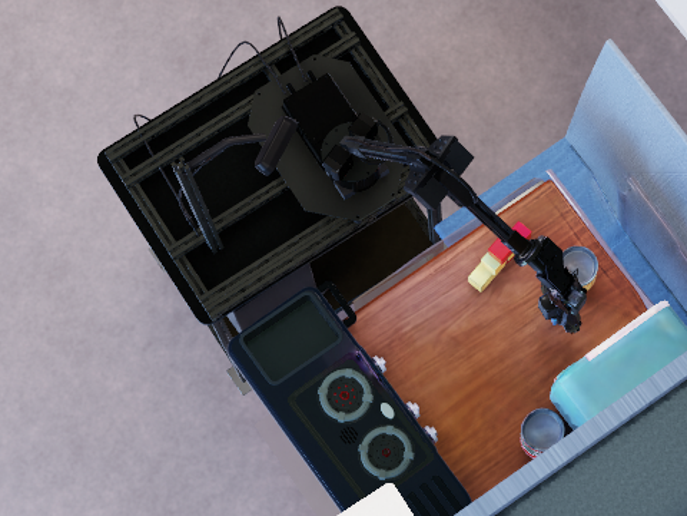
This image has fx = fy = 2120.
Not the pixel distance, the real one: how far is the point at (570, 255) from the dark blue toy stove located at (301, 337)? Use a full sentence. The vector from the point at (570, 255) to the dark blue toy stove located at (301, 337) has a length of 0.45 metres.
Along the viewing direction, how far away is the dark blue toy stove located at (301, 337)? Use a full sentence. The dark blue toy stove located at (301, 337) has a depth from the camera of 3.42 metres.
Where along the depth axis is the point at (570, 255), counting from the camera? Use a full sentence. Judging by eye, the point at (570, 255) is 3.39 metres from the camera.
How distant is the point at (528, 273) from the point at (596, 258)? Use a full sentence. The distance from the point at (596, 258) to the point at (528, 273) is 0.12 metres.
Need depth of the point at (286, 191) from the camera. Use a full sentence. The range from the camera to the point at (286, 191) is 3.53 metres.
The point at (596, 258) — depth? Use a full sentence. The depth at the point at (596, 258) is 3.38 metres.
